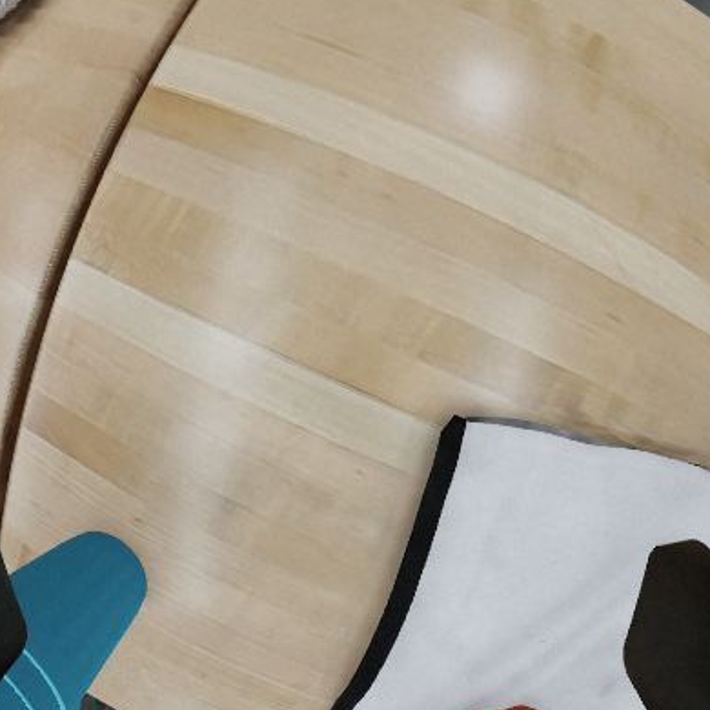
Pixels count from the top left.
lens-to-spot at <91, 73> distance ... 23.5 cm
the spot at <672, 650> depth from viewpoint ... 4.3 cm
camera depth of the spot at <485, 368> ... 23.8 cm
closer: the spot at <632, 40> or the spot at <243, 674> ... the spot at <632, 40>
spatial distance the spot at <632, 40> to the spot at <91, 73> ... 31.4 cm
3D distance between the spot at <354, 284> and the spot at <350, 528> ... 12.3 cm
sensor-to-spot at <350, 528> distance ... 24.8 cm
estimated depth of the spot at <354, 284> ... 23.8 cm
